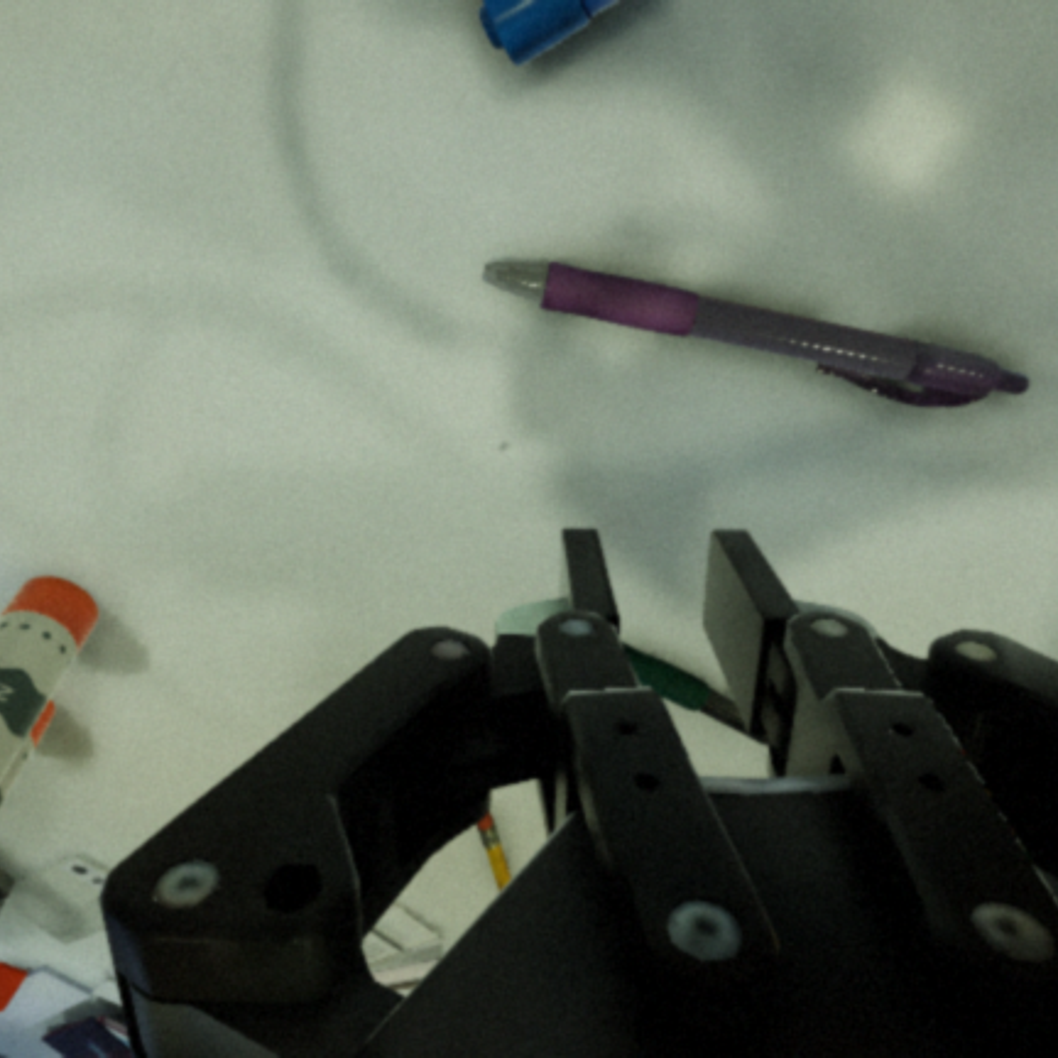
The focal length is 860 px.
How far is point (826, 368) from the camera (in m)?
0.221
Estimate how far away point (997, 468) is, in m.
0.246
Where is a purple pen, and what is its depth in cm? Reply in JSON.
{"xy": [939, 368], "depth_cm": 21.6}
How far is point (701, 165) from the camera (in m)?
0.200
